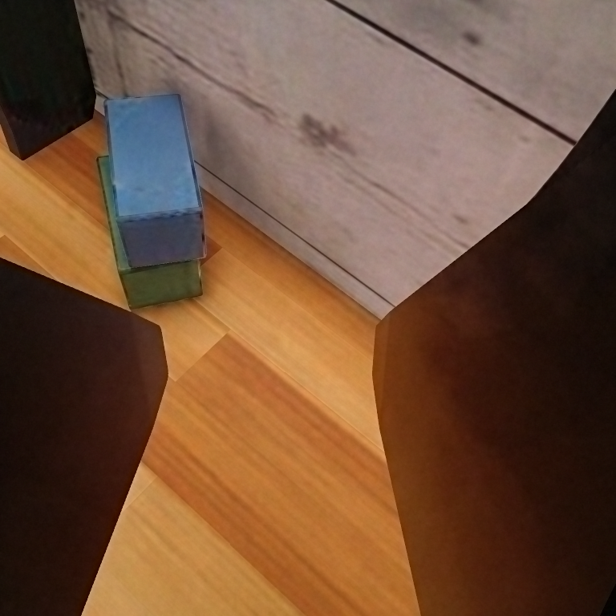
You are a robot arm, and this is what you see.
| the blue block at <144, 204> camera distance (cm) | 20.1 |
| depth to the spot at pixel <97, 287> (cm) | 25.0 |
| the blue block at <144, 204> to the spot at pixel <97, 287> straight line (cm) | 6.5 |
